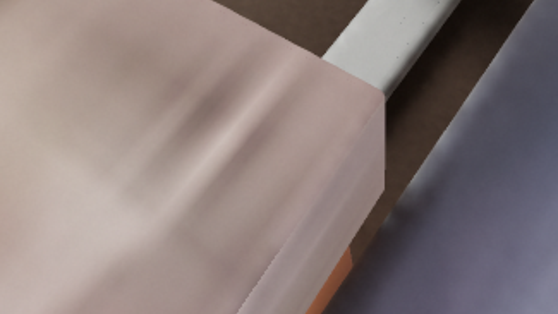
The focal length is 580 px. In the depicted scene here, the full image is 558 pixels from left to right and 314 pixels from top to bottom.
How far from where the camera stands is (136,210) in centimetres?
10.6

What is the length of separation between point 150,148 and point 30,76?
0.035m

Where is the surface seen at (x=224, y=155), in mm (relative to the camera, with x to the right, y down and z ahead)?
(-10, -1, 108)

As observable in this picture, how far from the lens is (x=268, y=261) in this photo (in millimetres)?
99

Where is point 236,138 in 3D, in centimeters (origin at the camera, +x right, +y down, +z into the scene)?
(-0.8, -0.4, 10.9)

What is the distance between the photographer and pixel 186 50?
11.9 centimetres

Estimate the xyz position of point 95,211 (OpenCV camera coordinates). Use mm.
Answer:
(-33, 10, 107)

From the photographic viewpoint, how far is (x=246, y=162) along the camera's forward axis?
0.106 m

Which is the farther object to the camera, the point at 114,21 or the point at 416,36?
the point at 416,36

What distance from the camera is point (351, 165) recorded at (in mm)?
111

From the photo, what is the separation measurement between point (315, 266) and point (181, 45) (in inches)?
2.15

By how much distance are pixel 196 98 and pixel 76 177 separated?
1.06 inches

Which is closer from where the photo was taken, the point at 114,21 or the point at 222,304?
the point at 222,304

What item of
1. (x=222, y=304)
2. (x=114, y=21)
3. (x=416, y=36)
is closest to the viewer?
(x=222, y=304)

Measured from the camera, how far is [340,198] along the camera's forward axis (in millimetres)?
117

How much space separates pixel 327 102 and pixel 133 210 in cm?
4.1

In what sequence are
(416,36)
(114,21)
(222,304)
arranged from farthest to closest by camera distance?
(416,36) > (114,21) > (222,304)

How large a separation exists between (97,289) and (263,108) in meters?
0.043

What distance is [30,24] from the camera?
0.129 metres

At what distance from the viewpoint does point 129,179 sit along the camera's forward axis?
10.9 centimetres

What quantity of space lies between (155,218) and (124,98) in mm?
27

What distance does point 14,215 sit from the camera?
109mm
